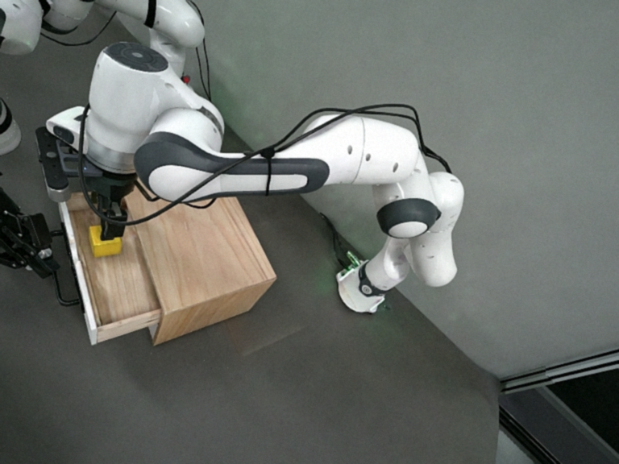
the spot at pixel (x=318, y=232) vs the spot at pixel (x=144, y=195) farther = The spot at pixel (x=318, y=232)
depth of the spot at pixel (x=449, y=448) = 94.1 cm
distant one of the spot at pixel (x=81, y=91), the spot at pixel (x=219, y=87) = The spot at pixel (x=219, y=87)
